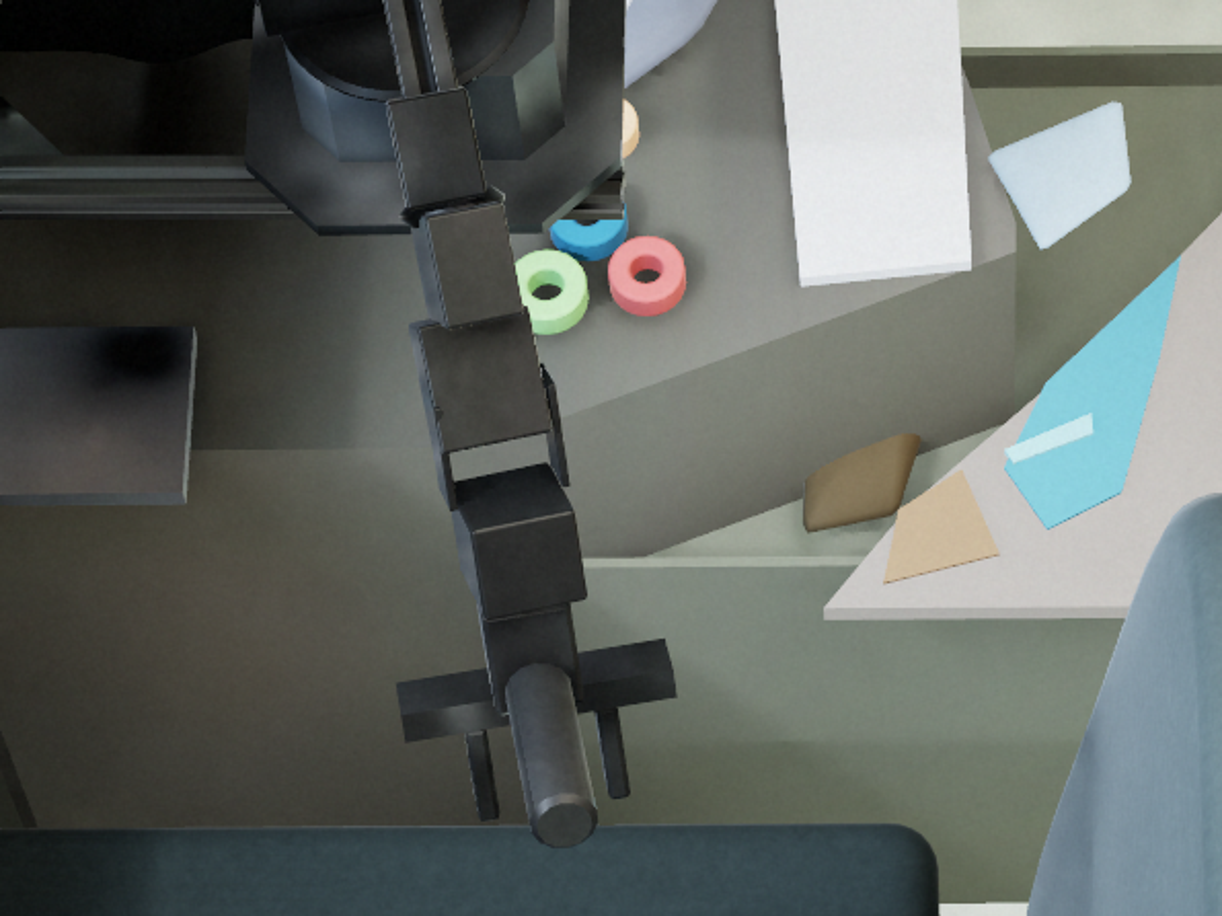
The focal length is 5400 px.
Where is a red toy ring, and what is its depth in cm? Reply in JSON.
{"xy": [629, 257], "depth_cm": 244.7}
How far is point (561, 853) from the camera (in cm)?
222.1
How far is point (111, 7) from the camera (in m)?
2.49
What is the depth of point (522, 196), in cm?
218.4
